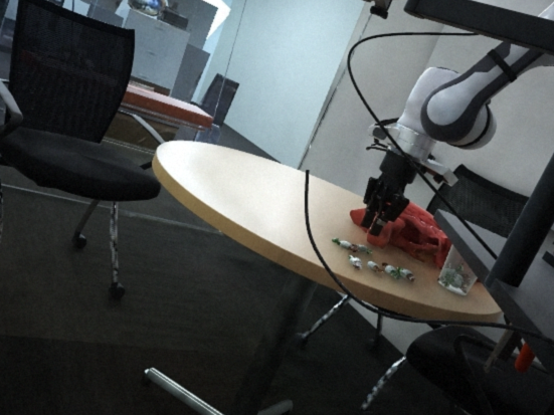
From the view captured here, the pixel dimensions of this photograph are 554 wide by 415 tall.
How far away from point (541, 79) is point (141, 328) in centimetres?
176.1

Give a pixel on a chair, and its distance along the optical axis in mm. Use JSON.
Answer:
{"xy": [49, 80], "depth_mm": 2087}

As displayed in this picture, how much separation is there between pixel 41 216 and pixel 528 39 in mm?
2528

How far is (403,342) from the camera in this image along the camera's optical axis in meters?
2.541

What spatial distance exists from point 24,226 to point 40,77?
29.32 inches

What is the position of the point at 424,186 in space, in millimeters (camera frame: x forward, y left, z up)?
(2634, -673, 96)

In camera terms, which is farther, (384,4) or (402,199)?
(402,199)

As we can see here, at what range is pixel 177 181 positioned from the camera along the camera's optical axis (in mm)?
1156

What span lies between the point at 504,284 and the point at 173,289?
2.090m

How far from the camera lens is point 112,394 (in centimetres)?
166.2

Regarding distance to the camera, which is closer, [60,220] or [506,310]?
[506,310]

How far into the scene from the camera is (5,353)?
1.657 metres

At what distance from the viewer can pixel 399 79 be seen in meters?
2.933

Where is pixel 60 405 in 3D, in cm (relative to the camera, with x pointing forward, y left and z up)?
(153.9, 56.8, -52.1)

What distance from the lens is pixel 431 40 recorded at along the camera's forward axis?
2798mm

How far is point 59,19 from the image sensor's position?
207.6 cm

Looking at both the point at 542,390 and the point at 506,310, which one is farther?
the point at 542,390

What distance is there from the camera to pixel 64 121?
2189 mm
